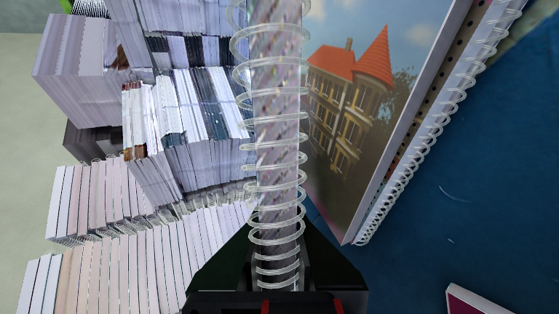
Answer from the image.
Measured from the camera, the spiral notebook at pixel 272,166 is 9.0cm away.
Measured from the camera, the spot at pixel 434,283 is 23.1cm away.
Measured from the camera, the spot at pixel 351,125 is 22.2cm away.
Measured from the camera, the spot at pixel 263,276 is 13.7cm away.
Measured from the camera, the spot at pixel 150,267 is 52.1cm away.
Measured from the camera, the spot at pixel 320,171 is 29.6cm away.
